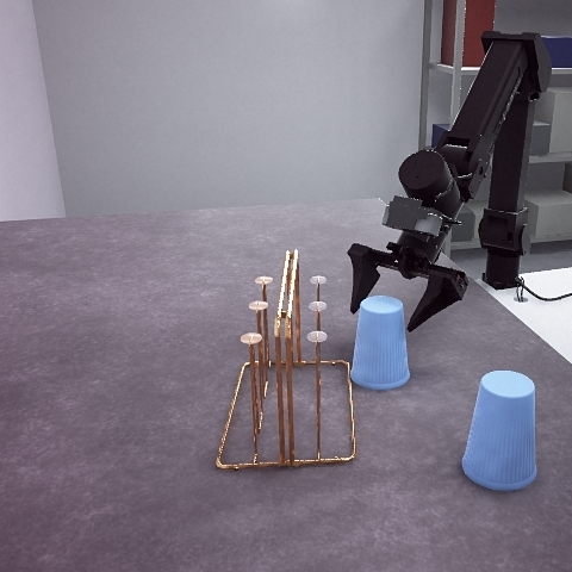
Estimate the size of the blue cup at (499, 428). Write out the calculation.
Actual span ≈ 12.2 cm
Edge pixels: (499, 370), (499, 490)
Span in the image = 490 − 370 = 120 px
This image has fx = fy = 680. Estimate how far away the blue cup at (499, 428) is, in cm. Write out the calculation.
Distance = focal length × actual span / span in the image = 680 × 12.2 / 120 = 69.1 cm
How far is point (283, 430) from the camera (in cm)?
71.4
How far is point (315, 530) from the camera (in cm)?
64.5
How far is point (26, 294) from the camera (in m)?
1.143
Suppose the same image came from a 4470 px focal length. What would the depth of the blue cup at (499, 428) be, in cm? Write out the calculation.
Distance = focal length × actual span / span in the image = 4470 × 12.2 / 120 = 454.4 cm
